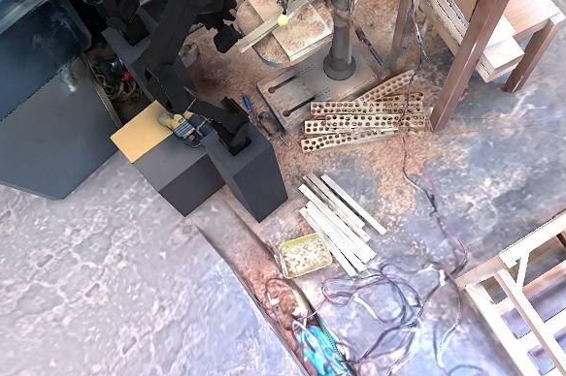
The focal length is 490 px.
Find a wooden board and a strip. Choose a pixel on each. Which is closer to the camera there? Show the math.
Wooden board: at (296, 32), depth ≈ 141.6 cm
Strip: at (327, 231), depth ≈ 171.7 cm
Compare the depths: 141.6 < 171.7
Answer: wooden board
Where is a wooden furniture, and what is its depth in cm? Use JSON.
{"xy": [482, 11], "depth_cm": 121.6}
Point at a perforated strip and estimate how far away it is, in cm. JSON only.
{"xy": [368, 104], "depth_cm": 178.9}
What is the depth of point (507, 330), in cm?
159.8
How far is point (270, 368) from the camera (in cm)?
164.4
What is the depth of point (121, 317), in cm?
167.6
